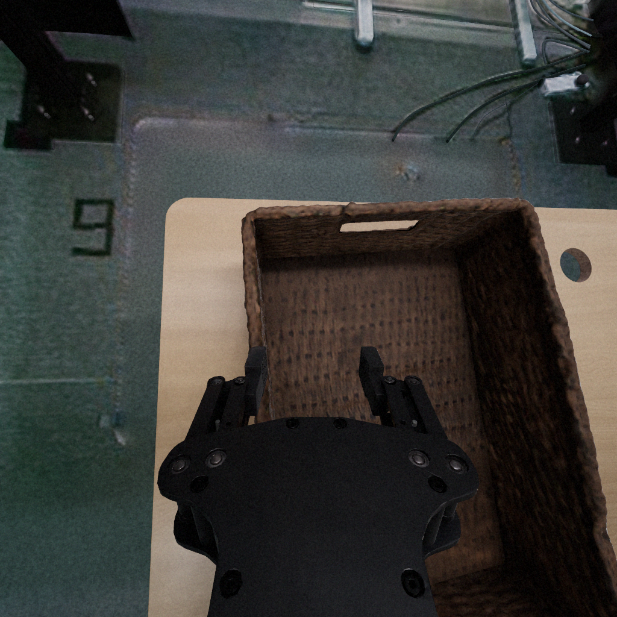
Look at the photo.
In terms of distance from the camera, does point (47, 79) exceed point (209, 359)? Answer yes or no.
Yes
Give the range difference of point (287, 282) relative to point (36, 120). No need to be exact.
-59 cm
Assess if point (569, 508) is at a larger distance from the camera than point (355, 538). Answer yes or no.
Yes
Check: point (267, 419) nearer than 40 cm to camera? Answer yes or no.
Yes
